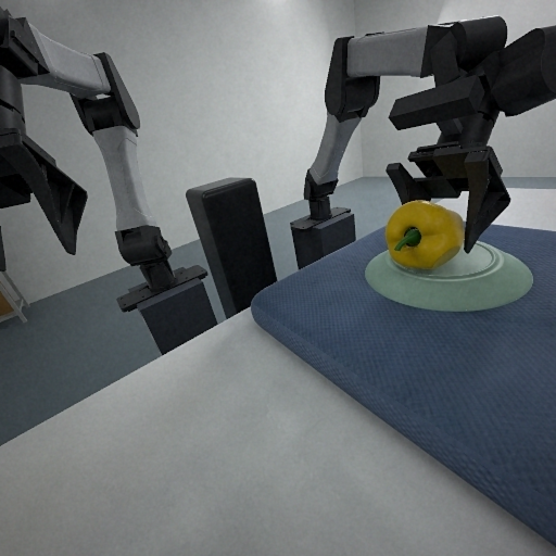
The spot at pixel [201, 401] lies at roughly 14 inches from the camera.
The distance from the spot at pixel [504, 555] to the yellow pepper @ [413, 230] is 12 inches.
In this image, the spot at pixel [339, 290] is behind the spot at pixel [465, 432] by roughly 8 inches.
